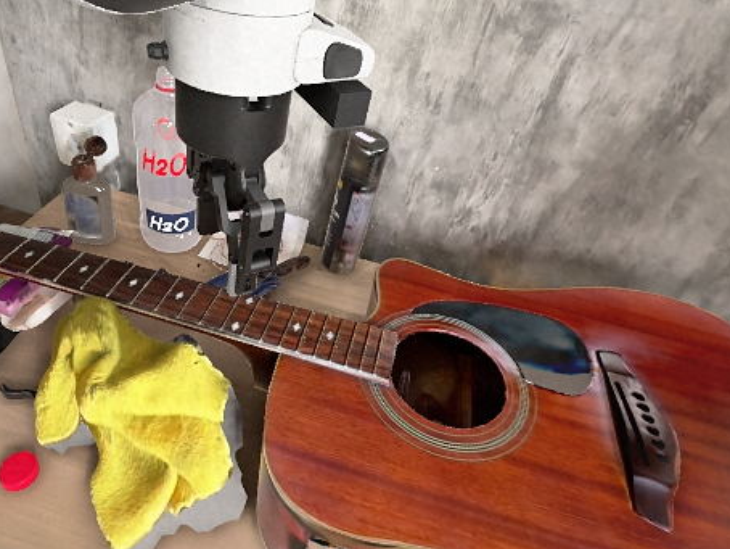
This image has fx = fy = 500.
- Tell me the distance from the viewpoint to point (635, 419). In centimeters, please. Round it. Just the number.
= 45
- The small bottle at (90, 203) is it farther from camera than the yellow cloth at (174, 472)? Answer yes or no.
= Yes
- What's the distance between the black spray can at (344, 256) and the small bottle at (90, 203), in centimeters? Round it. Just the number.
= 33
